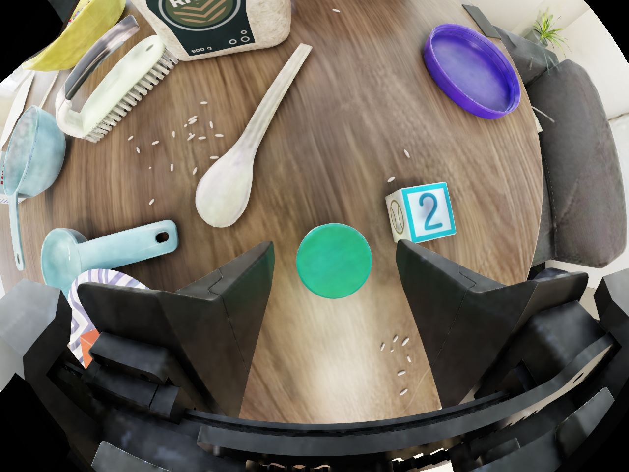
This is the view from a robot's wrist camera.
depth from camera for the purple lid at [455, 72] 5.9 inches
Which object lies further away from the lens, the green cylinder block at [327, 247] or the small teal measuring cup at [62, 243]? the small teal measuring cup
In this picture, how far from the camera is the wooden spoon at [218, 199]? 5.9 inches
what is distance between the toy alphabet block at [432, 206] and the wooden spoon at [218, 199] 5.1 inches
The small teal measuring cup at [62, 243] and the purple lid at [455, 72]: distance? 14.4 inches
How far from the camera would you say the surface at [262, 171] is? 6.0 inches
Tell me if the brush at [109, 89] is beyond 2 inches from the camera. yes
From this vantage point, how far off is the light blue measuring cup at [45, 170]? 4.8 inches
